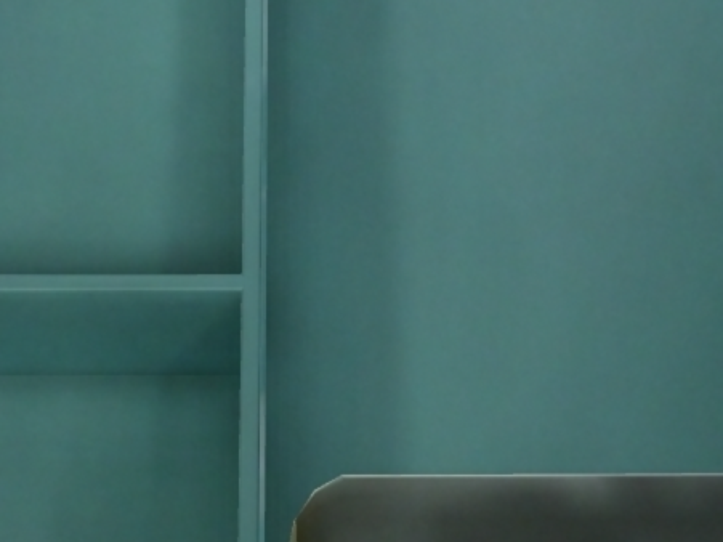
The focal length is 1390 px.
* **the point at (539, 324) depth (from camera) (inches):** 6.2
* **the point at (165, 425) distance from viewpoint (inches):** 5.9
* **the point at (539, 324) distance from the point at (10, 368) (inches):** 2.3
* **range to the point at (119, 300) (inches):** 5.2
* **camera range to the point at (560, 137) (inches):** 6.5
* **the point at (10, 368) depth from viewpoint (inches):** 5.9
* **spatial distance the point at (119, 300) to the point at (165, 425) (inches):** 1.0
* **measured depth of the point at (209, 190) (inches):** 6.4
